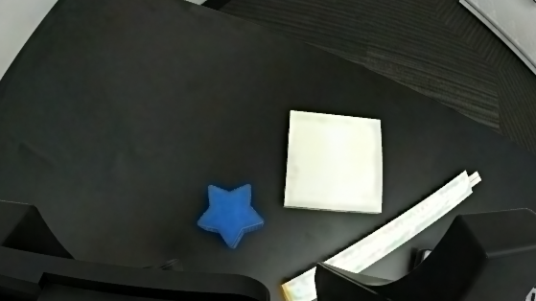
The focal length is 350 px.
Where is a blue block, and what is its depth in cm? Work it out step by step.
Location: (223, 203)
Endpoints: (209, 206), (263, 223)
Span in the image = sqrt((263 - 209)**2 + (223 - 206)**2) = 57 px
Physical span ~ 3.8 cm
Depth = focal length * physical span / span in the image = 350 * 3.8 / 57 = 23.3 cm
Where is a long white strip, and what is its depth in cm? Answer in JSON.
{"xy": [389, 232], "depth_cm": 25.3}
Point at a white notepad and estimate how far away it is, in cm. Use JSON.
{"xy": [320, 153], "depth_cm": 26.9}
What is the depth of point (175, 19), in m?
0.322
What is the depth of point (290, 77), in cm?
30.3
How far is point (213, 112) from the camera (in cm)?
29.0
